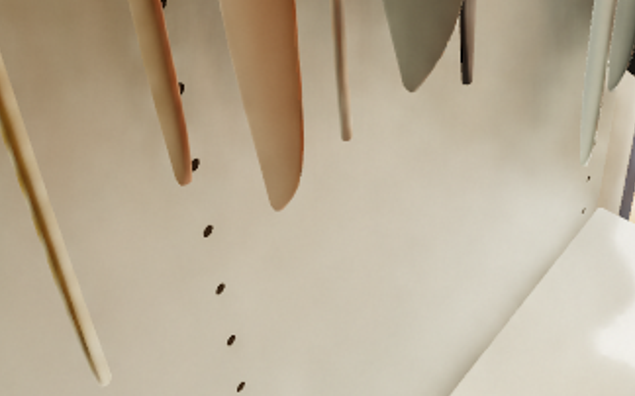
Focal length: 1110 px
[request] Depth of the surface at (20,324) from the viewer? Use a full sentence.
[reply] From the look of it, the surface at (20,324) is 316 millimeters from the camera.
[request] which of the surface at (377,155) and the surface at (567,46) does the camera see from farther away
Use a full sentence.
[reply] Measured from the camera, the farther of the surface at (377,155) and the surface at (567,46) is the surface at (567,46).
[request] How far into the scene is the surface at (526,130), counting from the camera? Use a full sentence.
[reply] Along the camera's viewing axis, the surface at (526,130) is 587 millimeters out.
[request] At what distance from the camera does the surface at (163,163) appear? Use a full sentence.
[reply] Seen from the camera, the surface at (163,163) lies at a depth of 338 millimeters.
[request] The surface at (81,118) — depth? Use a full sentence.
[reply] The camera sees the surface at (81,118) at a depth of 299 millimeters.
[request] The surface at (110,247) is how far from the surface at (163,163)? Use a full sentence.
[reply] The distance from the surface at (163,163) to the surface at (110,247) is 30 millimeters.
[request] Estimate depth: the surface at (110,247). Use a full sentence.
[reply] The distance between the lens and the surface at (110,247) is 335 millimeters.
[request] What's the straight distance from the surface at (567,46) over to the surface at (81,118)? Use a full sentence.
[reply] From the surface at (567,46) to the surface at (81,118) it is 349 millimeters.
